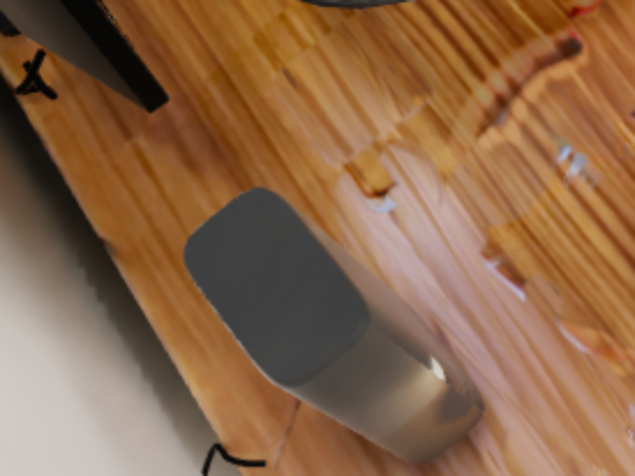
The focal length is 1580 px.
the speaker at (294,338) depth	63.3 cm.
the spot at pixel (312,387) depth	63.5 cm.
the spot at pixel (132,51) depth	75.6 cm.
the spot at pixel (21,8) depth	73.5 cm.
